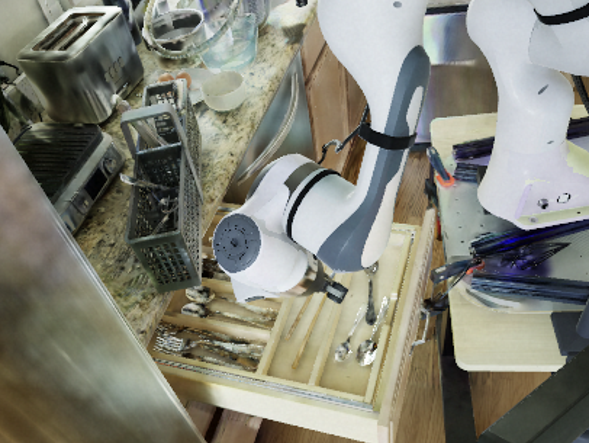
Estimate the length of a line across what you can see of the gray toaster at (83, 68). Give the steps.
Actual size: about 28.7 cm
Endpoints: (36, 95), (133, 40)
Size in pixels = sqrt((133 - 36)^2 + (95 - 40)^2) = 112 px
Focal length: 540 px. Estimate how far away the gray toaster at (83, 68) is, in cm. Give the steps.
Distance = focal length * actual size / size in pixels = 540 * 28.7 / 112 = 138.4 cm
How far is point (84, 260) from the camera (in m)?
0.579
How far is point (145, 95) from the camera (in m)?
1.171
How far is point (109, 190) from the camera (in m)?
1.215
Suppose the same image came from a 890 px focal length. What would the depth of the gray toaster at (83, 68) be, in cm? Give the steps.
Distance = focal length * actual size / size in pixels = 890 * 28.7 / 112 = 228.1 cm
